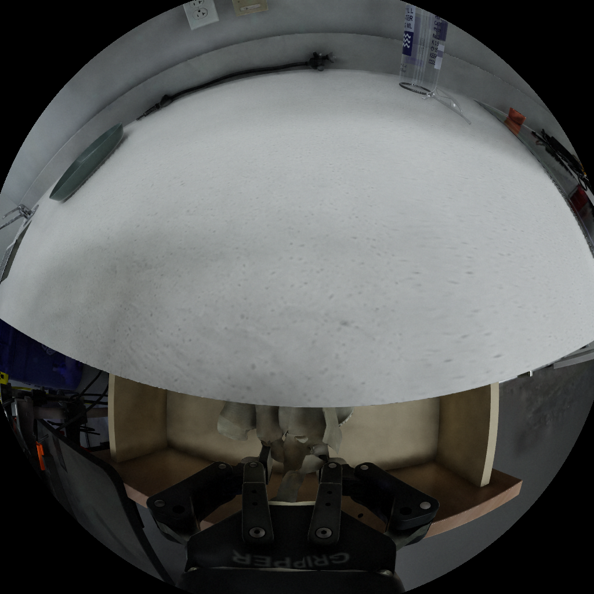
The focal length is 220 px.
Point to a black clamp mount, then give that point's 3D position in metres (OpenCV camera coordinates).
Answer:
(317, 64), at (0.043, -0.500, 0.269)

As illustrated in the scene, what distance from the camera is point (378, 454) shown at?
20.0 cm

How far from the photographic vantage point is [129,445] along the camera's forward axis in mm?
156

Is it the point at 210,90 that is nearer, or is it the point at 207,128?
the point at 207,128

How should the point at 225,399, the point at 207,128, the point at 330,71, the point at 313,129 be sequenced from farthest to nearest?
the point at 330,71, the point at 207,128, the point at 313,129, the point at 225,399

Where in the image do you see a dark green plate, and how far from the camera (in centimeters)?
(111,137), 23.9 centimeters

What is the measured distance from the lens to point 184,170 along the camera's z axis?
0.17 metres

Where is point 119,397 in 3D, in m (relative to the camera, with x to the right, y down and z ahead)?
(-0.195, 0.110, 0.163)

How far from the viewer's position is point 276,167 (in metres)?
0.15

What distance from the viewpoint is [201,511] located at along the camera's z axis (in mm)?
67

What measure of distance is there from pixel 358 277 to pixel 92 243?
26.2 centimetres

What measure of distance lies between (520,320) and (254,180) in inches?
8.48

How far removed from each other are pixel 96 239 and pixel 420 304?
0.29 m

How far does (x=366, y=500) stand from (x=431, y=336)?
105 millimetres

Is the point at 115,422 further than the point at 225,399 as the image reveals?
Yes

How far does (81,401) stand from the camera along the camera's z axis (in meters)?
0.19

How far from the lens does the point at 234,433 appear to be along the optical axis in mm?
148

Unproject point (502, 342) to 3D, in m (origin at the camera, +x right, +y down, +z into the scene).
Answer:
(0.123, 0.027, 0.086)

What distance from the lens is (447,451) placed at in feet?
0.54
